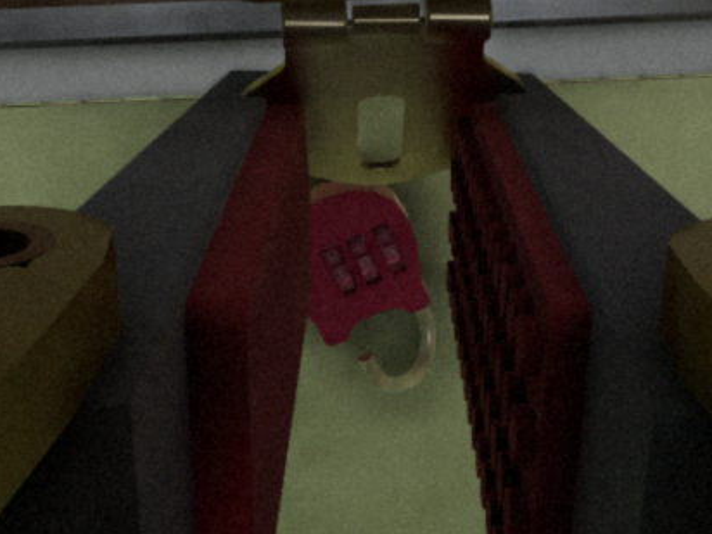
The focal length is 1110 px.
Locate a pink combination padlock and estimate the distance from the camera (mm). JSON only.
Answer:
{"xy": [356, 227], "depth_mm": 236}

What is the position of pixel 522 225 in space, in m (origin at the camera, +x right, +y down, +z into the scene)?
(0.010, -0.002, 0.065)

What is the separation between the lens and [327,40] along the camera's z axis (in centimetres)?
8.6

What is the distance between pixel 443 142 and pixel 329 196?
13.1 cm

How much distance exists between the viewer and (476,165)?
8.5 cm

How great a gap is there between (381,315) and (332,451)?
0.036 meters

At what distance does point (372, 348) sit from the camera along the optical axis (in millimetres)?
258

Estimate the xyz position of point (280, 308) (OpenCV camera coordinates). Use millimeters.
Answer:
(-5, 3, 74)

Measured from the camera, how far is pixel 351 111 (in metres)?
0.097

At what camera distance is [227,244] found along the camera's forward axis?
0.062 meters

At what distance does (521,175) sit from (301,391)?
0.190m

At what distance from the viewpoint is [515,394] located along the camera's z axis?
0.199 ft

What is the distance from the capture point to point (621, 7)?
0.769 feet

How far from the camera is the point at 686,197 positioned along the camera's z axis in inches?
9.85

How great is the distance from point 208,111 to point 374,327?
170 millimetres
